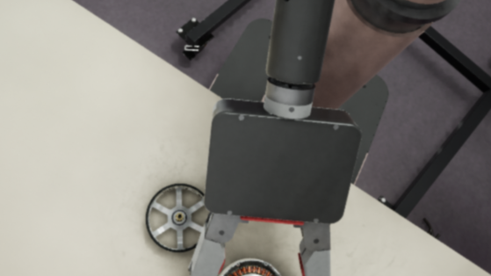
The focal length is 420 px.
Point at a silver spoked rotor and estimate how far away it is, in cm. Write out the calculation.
Position in the image: (169, 225)
Edges: (172, 252), (176, 183)
Size in the image = √((176 − 172)² + (252 − 183)²) = 69 px
Real size ≈ 8.4 cm
Distance = focal length × real size ÷ size in the image = 420 × 8.4 ÷ 69 = 51.1 cm
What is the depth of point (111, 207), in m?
0.549
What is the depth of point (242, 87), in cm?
122.6
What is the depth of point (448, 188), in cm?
145.9
